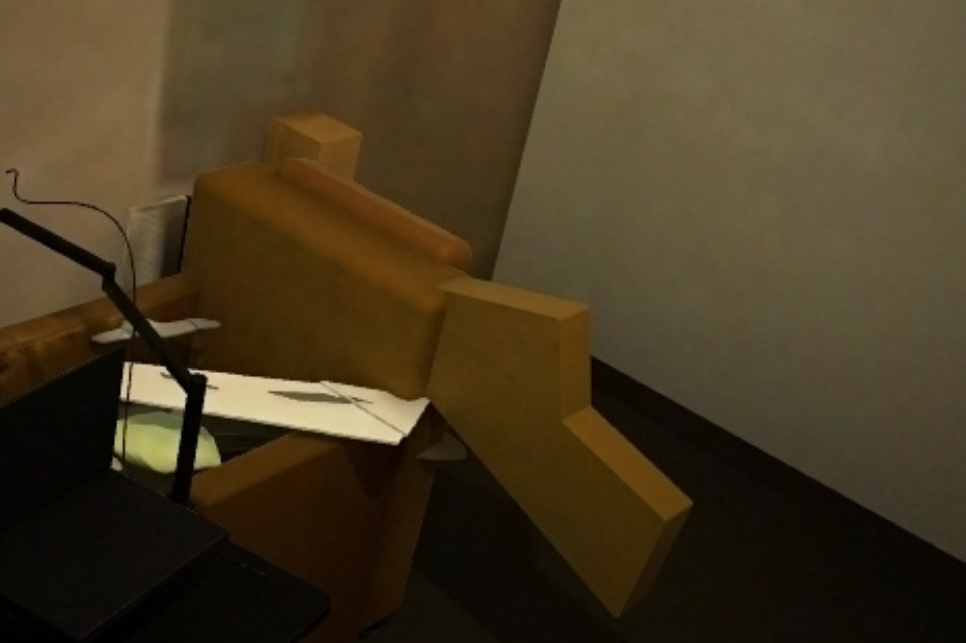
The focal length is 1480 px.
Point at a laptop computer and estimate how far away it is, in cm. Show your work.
Pixel: (17, 458)
Edges: (6, 401), (122, 616)
Size in pixels = sqrt((122 - 6)**2 + (616 - 401)**2) = 244 px
Actual size ~ 35.1 cm
Distance from the camera = focal length * actual size / size in pixels = 1480 * 35.1 / 244 = 212.9 cm
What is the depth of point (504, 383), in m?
3.032
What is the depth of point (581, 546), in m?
3.014
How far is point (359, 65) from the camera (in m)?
3.978
